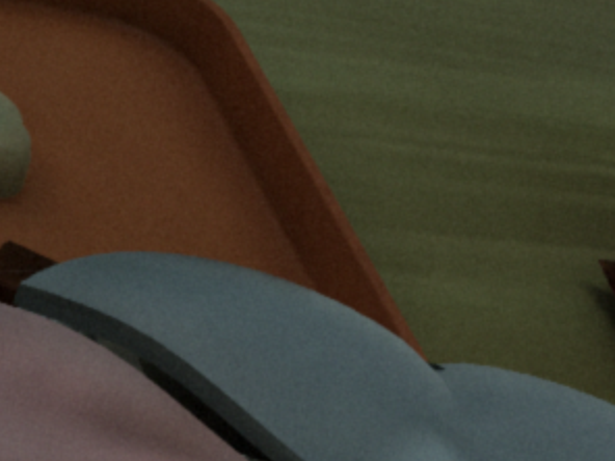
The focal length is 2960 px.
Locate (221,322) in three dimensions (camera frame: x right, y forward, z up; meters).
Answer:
(-0.010, 0.351, -0.011)

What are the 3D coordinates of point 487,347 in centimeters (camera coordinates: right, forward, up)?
(4.3, 70.1, -2.8)

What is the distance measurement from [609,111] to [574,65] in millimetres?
25

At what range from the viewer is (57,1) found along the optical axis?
764mm

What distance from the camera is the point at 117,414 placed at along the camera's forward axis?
12.86 inches

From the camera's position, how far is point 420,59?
0.829 metres

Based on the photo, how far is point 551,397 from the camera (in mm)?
373

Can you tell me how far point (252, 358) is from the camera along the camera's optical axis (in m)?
0.345

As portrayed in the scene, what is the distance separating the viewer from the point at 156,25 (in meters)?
0.770

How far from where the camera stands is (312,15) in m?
0.828

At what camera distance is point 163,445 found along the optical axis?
325 mm

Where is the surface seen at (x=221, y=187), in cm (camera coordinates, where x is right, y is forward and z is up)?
(-2.1, 71.5, 1.0)

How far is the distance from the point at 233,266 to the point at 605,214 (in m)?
0.420

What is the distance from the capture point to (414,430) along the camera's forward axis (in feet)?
1.131

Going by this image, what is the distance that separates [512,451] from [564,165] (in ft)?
1.508
